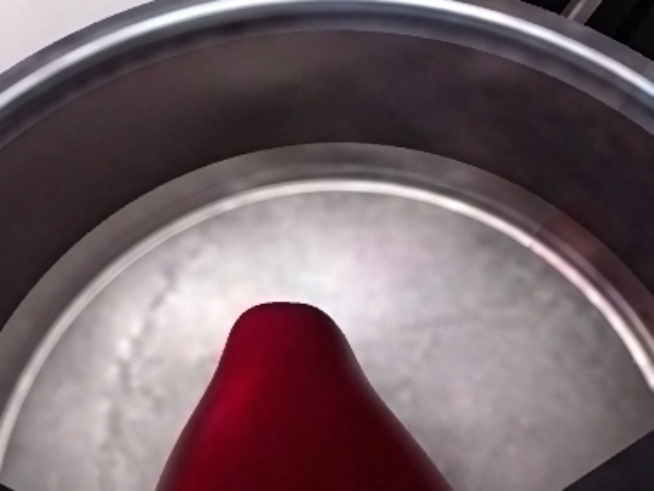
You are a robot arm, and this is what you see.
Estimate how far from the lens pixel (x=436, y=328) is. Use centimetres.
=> Around 10.5 cm.
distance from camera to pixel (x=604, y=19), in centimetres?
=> Depth: 11.7 cm.
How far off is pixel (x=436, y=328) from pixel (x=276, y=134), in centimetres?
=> It comes to 2.9 cm.
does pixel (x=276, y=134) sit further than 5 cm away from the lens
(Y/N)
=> Y
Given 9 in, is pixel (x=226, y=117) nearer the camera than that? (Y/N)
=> Y
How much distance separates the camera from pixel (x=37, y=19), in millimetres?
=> It's about 125 mm away.
